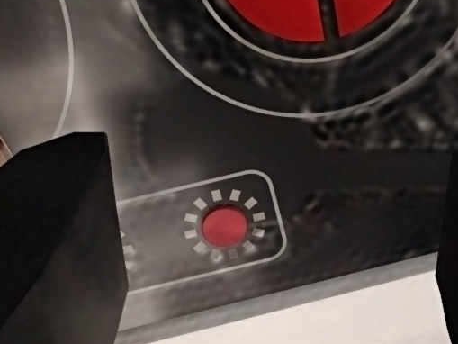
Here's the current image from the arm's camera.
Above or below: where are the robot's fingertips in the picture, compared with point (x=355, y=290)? Above.
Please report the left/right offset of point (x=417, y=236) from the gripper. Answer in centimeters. 3.9 cm right.
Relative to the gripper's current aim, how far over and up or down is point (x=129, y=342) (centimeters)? 4.4 cm left and 9.4 cm down.
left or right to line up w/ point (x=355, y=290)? Right.
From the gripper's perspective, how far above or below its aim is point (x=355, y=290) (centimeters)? 8.4 cm down.
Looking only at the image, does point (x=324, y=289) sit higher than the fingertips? No.
